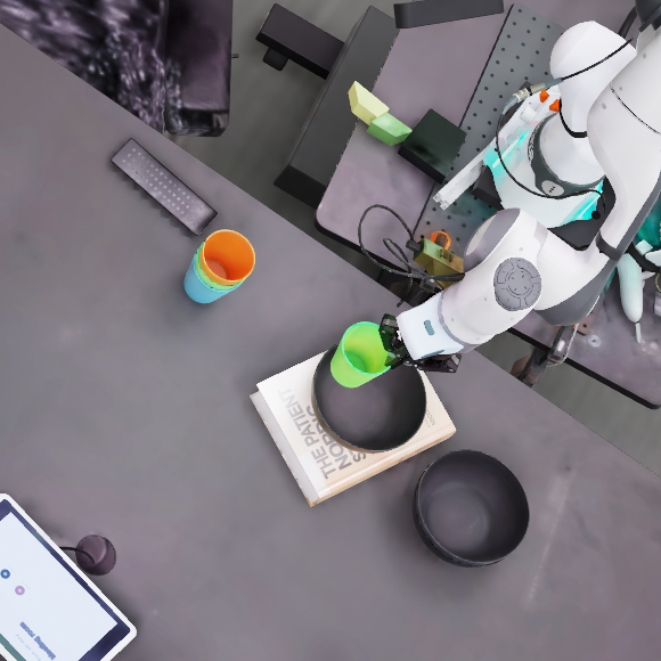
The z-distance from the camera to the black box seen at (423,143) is 4.82 m.
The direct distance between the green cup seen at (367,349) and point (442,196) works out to 0.36 m.
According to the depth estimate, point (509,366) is 5.66 m from the camera.
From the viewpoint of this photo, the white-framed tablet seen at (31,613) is 4.37 m away.
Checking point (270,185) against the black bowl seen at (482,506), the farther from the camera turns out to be point (270,185).
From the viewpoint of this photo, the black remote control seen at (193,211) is 4.69 m away.
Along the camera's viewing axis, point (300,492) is 4.62 m out.
